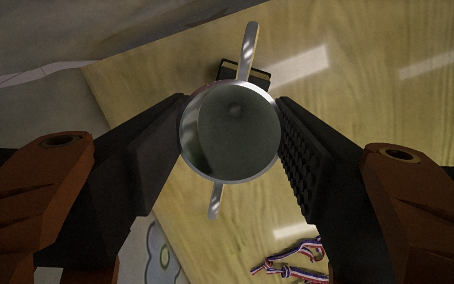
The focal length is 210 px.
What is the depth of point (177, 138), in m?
0.084
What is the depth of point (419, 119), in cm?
21.8
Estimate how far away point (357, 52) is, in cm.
19.8
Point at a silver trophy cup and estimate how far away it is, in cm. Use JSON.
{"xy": [239, 134], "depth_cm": 12.3}
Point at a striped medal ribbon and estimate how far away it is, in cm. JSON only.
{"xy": [304, 249], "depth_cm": 28.4}
